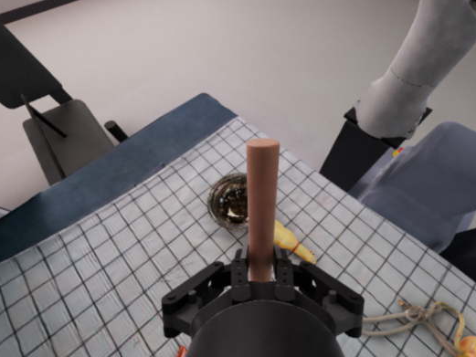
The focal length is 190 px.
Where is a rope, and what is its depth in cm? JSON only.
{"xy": [420, 311], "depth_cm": 33.0}
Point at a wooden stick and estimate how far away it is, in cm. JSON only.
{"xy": [259, 193], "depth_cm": 15.3}
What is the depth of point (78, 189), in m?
0.454
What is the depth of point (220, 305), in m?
0.117
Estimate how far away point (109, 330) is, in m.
0.333
